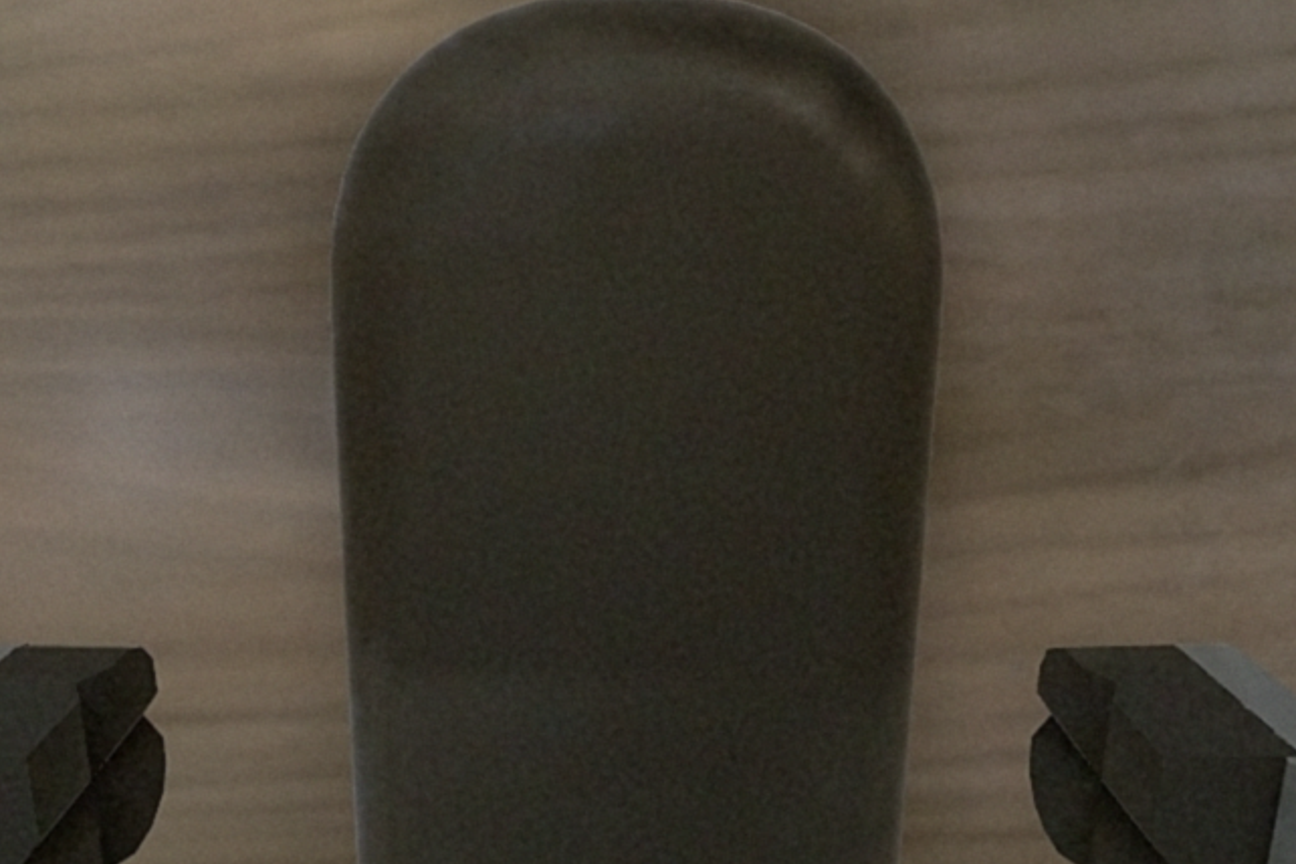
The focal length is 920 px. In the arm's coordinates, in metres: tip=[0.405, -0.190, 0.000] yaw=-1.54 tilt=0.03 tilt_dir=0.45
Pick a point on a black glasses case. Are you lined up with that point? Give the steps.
Black glasses case: pixel (618, 651)
Spot straight below the gripper: (599, 651)
Error right in the picture ≈ 0.002 m
Error up in the picture ≈ 0.000 m
Picture right, in the arm's axes = (cos(yaw), sin(yaw)) = (cos(-1.54), sin(-1.54)) = (0.031, -1.000)
Picture up, in the arm's axes = (-sin(yaw), cos(yaw)) = (1.000, 0.031)
Move = error right × picture right + error up × picture up = 0.002 × (0.031, -1.000) + 0.000 × (1.000, 0.031) = (0.000, -0.002) m
Target = tip + move = (0.405, -0.190) + (0.000, -0.002) = (0.405, -0.192) m
Length of the move = √(0.000² + (-0.002)²) = 0.002 m
Lined up (within 0.02 m)? 0.002 < 0.02, so yes
